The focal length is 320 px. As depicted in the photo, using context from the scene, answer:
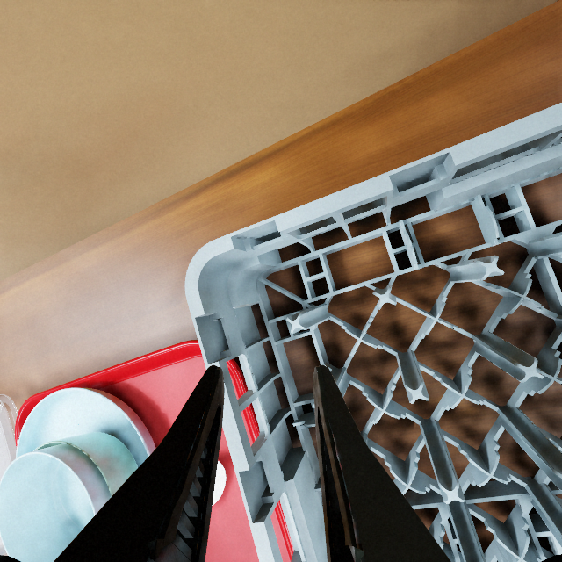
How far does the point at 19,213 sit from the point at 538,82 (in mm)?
424

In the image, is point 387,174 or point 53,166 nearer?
point 387,174

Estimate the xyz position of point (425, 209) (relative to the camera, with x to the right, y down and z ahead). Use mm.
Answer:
(115, -57, 255)

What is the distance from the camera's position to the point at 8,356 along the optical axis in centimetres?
40.0

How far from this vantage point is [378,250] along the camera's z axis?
26.6cm

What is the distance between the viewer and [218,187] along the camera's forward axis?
31.2 cm

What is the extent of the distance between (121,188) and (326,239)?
18.8 centimetres

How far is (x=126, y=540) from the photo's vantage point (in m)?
0.060

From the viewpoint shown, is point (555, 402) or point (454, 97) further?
point (454, 97)

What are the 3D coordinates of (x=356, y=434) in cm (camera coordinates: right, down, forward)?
(2.0, 4.0, 8.4)

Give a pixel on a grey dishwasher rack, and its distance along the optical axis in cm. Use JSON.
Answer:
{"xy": [221, 263], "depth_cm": 21.7}

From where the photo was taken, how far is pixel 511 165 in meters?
0.184

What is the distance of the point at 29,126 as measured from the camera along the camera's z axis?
19.3 cm

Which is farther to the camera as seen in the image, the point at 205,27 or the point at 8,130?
the point at 8,130

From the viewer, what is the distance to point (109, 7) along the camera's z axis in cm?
14.5

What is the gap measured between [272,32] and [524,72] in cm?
19.1

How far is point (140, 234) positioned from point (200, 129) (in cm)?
14.5

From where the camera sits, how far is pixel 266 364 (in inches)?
11.38
